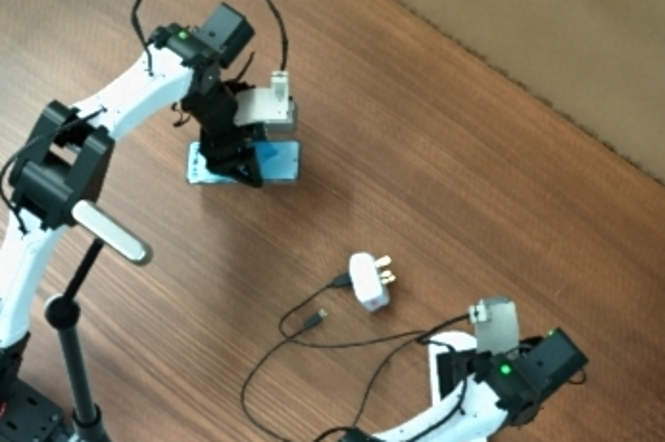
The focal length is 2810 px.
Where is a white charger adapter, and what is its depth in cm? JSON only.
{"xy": [364, 266], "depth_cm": 365.5}
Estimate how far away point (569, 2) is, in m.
3.55
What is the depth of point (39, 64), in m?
3.77
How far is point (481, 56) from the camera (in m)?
3.85
